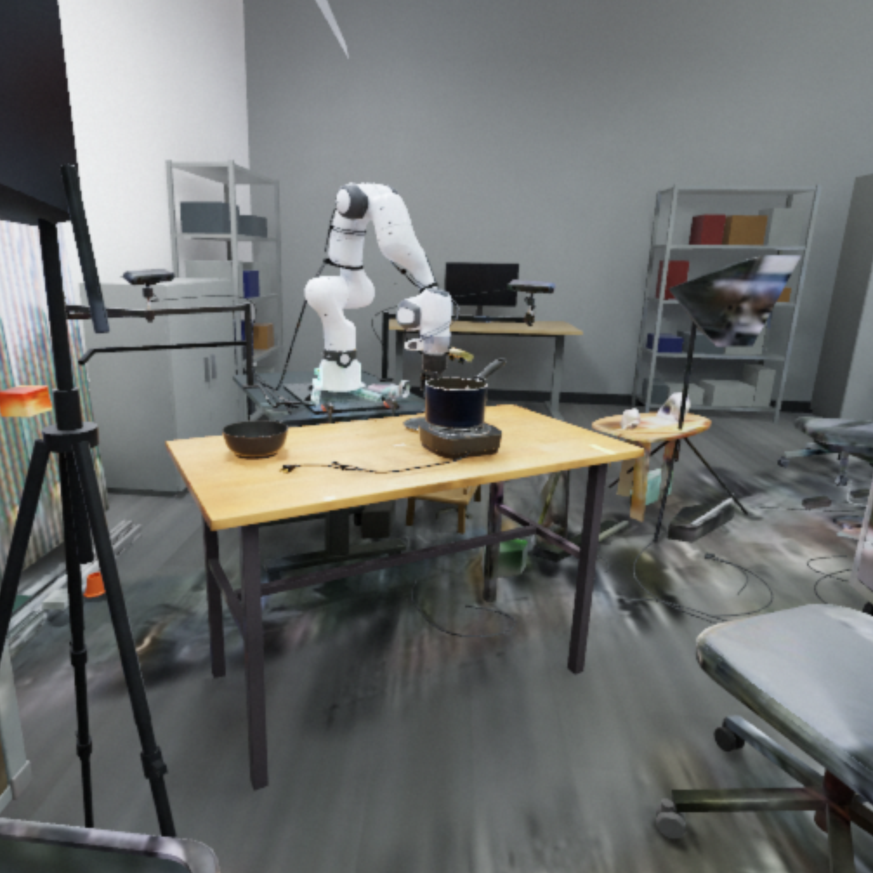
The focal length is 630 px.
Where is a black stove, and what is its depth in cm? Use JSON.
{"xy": [478, 446], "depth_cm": 163.0}
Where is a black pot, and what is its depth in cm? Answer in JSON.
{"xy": [453, 401], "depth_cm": 160.2}
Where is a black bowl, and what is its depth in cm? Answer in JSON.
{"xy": [262, 445], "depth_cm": 158.1}
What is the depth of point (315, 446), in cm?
172.7
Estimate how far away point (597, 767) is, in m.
1.591
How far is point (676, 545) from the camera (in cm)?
284.2
